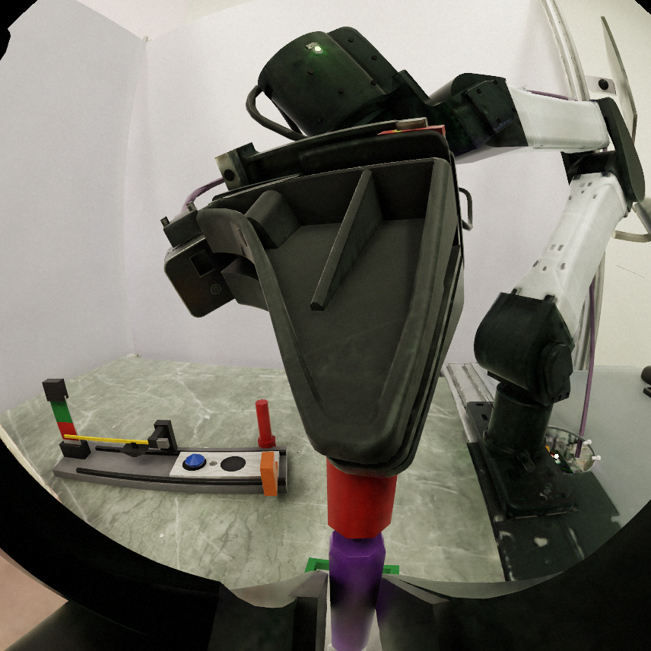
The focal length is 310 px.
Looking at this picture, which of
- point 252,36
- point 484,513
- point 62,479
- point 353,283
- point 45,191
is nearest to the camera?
point 353,283

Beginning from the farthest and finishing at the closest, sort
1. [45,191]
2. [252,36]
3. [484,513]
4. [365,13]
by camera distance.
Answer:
[252,36] > [365,13] > [45,191] > [484,513]

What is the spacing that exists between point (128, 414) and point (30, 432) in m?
0.166

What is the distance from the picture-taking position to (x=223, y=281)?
0.171 meters

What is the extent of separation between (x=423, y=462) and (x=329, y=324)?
0.269 m

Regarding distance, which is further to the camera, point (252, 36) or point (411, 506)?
point (252, 36)

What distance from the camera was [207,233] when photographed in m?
0.124

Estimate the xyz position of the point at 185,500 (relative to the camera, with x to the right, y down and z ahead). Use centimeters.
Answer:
(-12.3, 14.9, 22.4)

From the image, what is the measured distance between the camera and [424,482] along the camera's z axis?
24.7cm

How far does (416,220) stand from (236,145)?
62.1 cm

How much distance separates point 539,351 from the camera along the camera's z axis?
20.7 cm

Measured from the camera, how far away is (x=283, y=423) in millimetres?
364

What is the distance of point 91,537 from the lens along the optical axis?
0.011m

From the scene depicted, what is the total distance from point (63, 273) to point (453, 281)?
70.5cm

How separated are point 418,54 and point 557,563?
0.778 meters

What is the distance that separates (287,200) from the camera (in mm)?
105

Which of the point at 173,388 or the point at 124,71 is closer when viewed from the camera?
the point at 173,388

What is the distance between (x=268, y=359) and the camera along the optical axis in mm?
643

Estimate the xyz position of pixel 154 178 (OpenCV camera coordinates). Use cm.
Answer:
(-40.3, -35.2, 61.4)

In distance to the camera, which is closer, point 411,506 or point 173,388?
point 411,506

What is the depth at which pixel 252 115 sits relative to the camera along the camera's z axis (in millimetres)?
143

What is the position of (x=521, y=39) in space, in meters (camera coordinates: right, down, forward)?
(0.408, -0.628, 0.380)

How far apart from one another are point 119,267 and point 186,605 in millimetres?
832
